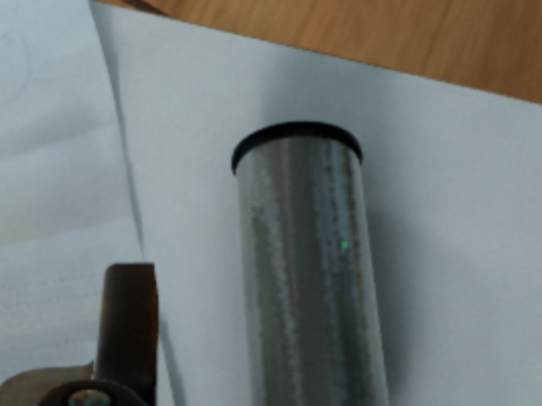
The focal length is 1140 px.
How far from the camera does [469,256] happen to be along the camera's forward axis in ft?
0.991

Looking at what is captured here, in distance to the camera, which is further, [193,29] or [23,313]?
[193,29]

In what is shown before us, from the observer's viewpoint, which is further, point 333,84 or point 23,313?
point 333,84

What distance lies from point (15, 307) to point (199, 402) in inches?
2.21

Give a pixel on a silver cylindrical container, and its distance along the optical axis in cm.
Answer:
[307,313], 26.0 cm

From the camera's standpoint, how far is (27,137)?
326 mm

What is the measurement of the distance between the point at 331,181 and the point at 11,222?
0.307 ft

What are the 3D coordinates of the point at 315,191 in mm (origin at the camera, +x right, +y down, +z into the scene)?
(11, -3, 276)

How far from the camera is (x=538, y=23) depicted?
3.989 ft

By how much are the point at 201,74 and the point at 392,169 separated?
64 mm

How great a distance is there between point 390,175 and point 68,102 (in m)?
0.096

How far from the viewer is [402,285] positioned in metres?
0.299

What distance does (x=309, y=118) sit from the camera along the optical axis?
32.6cm

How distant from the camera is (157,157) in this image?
322mm

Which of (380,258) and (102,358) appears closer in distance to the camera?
(102,358)

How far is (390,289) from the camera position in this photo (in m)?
0.298

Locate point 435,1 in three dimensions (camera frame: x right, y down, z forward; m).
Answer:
(0.175, -0.217, 1.236)

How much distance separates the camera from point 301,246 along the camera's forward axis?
26.9 centimetres
